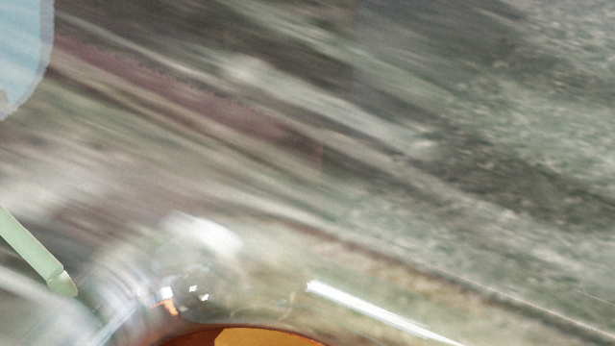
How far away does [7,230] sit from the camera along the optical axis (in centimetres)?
66.8

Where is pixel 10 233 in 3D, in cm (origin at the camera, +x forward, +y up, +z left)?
(66.8, -1.7, 8.4)

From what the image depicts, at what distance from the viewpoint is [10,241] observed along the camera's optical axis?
66.8cm

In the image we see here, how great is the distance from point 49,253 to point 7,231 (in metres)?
0.014

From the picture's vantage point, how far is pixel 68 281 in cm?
66.5

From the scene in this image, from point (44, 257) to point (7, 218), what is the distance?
1.6 cm

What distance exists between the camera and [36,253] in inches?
26.19

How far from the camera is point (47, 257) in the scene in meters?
0.665

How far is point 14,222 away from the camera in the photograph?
2.196 ft

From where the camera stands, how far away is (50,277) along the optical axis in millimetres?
664

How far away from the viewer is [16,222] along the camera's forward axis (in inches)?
26.37

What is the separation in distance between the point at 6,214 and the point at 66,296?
3.0cm

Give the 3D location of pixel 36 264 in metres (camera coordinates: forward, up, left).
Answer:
(0.665, -0.026, 0.076)

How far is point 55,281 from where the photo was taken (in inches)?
26.14

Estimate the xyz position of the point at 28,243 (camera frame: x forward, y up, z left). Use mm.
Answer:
(666, -20, 79)
